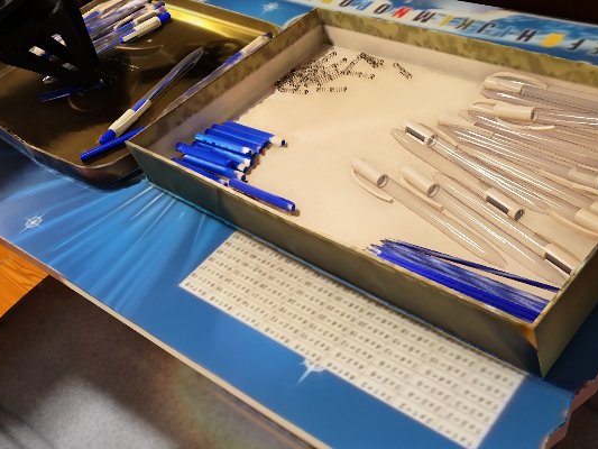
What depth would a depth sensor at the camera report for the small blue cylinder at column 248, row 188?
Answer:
Approx. 508 millimetres.
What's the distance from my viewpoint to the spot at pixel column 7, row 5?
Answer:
Approx. 555 millimetres.
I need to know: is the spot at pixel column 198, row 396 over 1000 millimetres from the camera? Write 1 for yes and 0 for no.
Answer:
0
